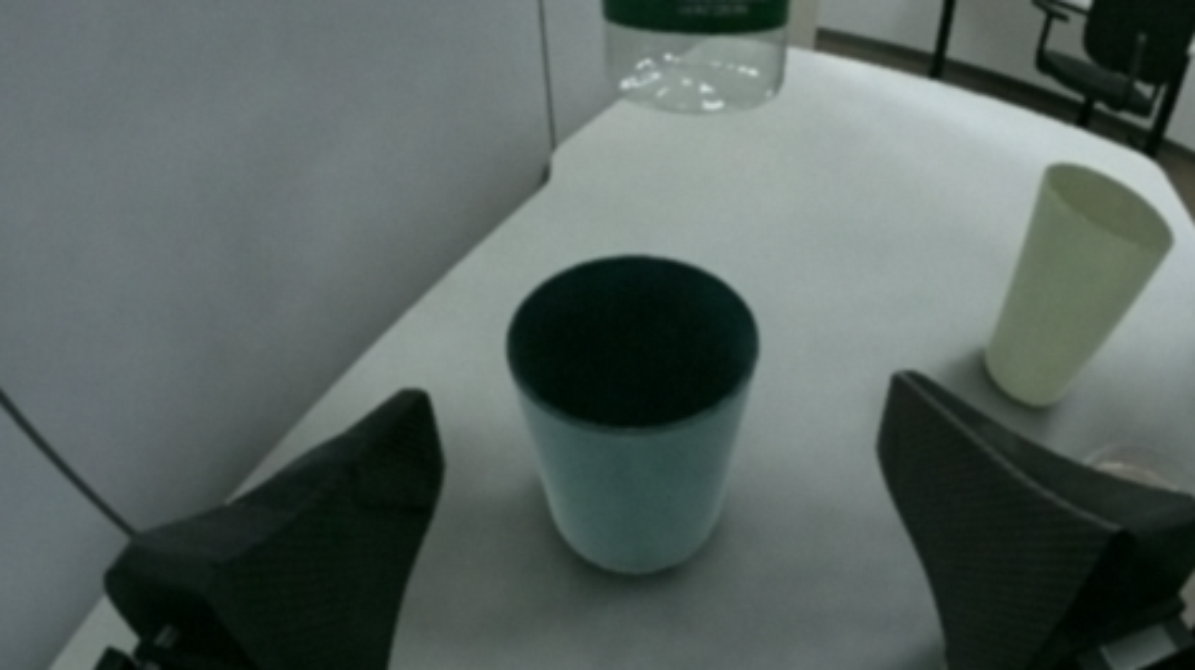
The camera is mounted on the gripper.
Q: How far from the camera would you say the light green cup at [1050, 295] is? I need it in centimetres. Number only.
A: 22.2
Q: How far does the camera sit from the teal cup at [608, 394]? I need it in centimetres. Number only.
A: 23.4
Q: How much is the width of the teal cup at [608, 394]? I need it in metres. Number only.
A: 0.060
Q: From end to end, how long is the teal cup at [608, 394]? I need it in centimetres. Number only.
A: 11.0
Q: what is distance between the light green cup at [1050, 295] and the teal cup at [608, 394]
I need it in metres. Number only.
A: 0.205
